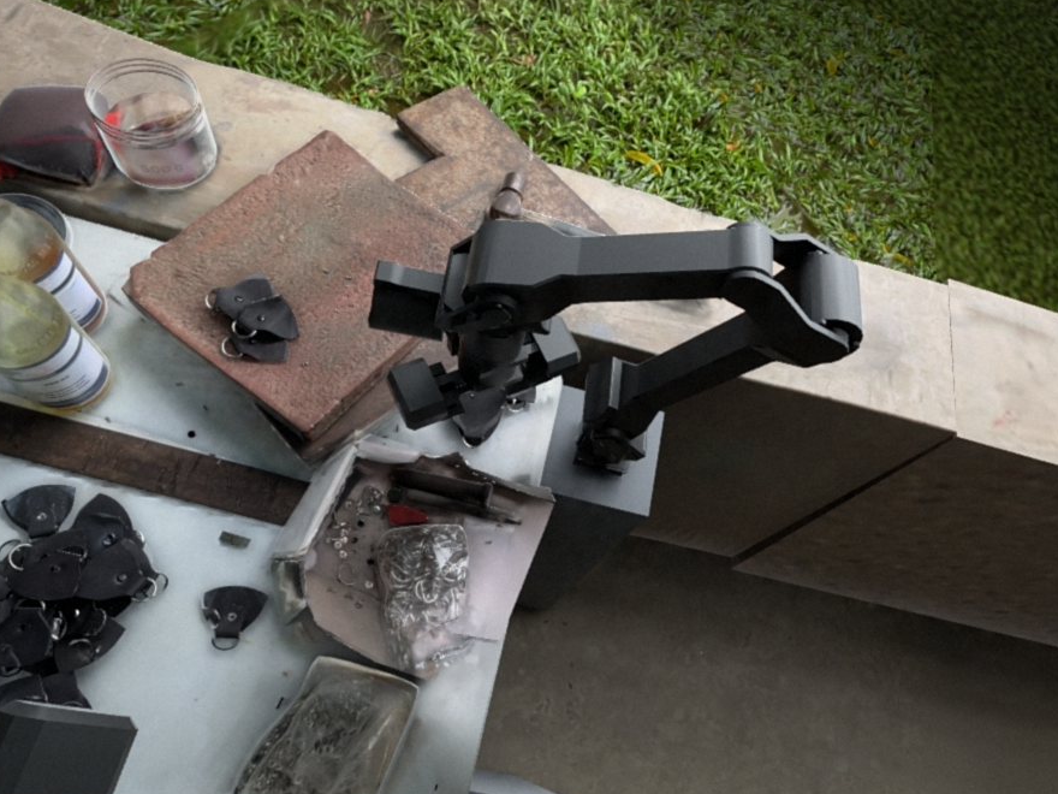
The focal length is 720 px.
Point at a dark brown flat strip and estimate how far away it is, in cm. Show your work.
Pixel: (77, 432)
Opposite edges: (134, 488), (148, 433)
Size in the image = √((148 − 134)² + (488 − 433)²) = 57 px
Real size ≈ 6.0 cm
Distance = focal length × real size ÷ size in the image = 720 × 6.0 ÷ 57 = 75.8 cm
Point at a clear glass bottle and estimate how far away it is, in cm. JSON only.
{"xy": [64, 368], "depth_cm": 68.1}
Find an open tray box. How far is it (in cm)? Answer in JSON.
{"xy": [327, 487], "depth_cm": 72.8}
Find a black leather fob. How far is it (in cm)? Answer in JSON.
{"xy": [242, 609], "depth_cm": 70.9}
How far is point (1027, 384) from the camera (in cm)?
104.3
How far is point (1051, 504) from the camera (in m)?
1.11
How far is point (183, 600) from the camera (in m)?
0.70
